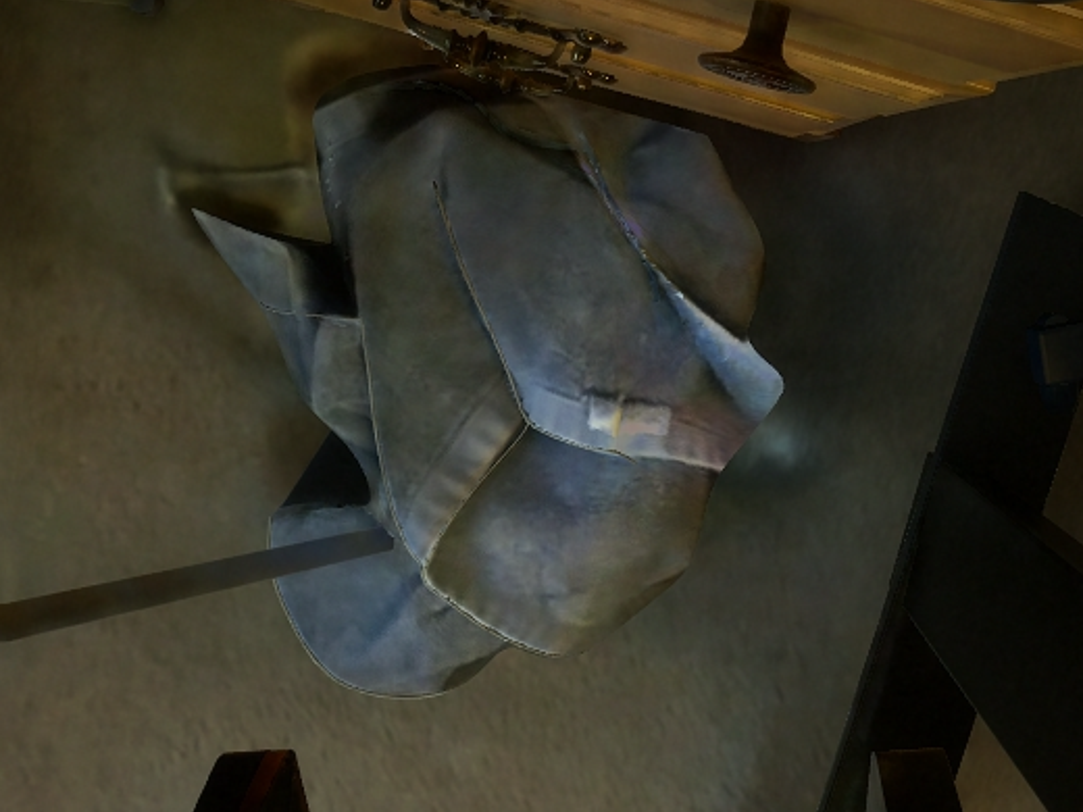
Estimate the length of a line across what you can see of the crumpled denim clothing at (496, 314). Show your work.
Actual size ≈ 36.2 cm
Edge pixels: (442, 66), (570, 655)
Size in the image = √((570 − 442)² + (655 − 66)²) = 603 px
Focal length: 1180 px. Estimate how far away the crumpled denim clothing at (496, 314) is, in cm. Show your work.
Depth = focal length × actual size / size in the image = 1180 × 36.2 / 603 = 70.8 cm
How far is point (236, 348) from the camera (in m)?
0.814
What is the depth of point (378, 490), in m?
0.673
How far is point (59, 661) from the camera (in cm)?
83.4
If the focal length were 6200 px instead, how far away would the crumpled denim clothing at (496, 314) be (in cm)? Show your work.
Depth = focal length × actual size / size in the image = 6200 × 36.2 / 603 = 372.2 cm
